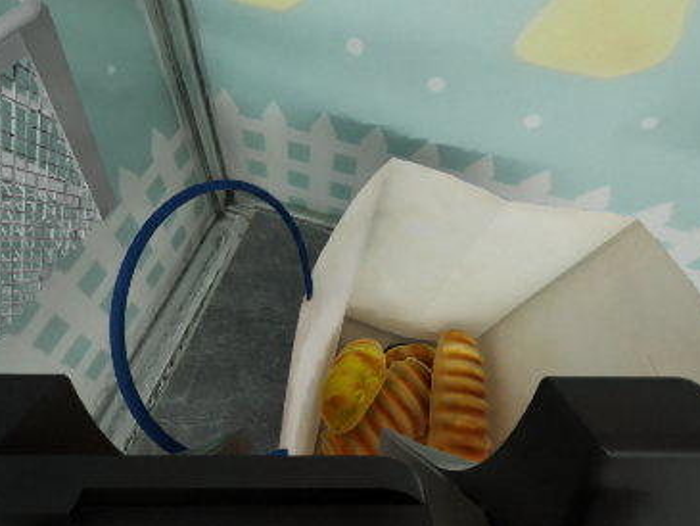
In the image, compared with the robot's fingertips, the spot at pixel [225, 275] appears higher.
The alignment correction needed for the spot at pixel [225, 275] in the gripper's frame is 0.12 meters to the left and 0.11 meters down.
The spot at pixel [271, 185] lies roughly 0.44 meters from the fingertips.
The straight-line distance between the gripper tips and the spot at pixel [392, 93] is 0.33 meters.
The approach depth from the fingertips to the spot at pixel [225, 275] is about 0.33 meters.
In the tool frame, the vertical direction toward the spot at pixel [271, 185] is down.
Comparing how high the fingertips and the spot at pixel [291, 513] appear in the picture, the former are higher.
